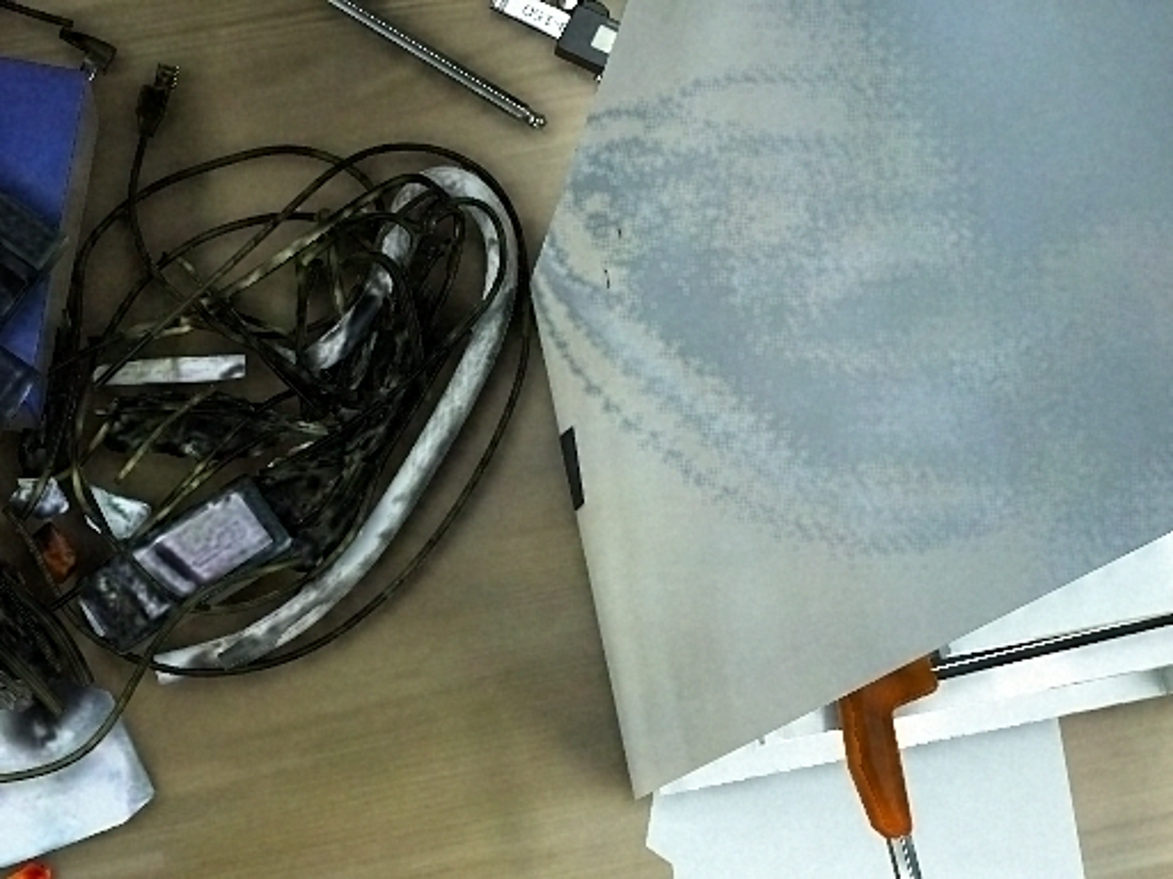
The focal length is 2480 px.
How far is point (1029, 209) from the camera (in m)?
0.570
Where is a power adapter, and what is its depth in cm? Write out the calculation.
Position in the image: (216, 523)
Edges: (158, 582), (273, 510)
Apparent size = √((273 - 158)² + (582 - 510)²) = 136 px
Physical size ≈ 7.1 cm
Depth = focal length · physical size / apparent size = 2480 · 7.1 / 136 = 129.5 cm
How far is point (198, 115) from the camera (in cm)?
138.3
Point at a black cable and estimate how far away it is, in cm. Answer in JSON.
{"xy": [101, 56], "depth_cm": 137.5}
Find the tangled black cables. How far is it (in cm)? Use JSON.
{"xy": [198, 422], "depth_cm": 133.1}
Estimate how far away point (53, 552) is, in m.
1.299
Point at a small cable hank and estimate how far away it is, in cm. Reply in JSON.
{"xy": [26, 671], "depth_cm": 127.8}
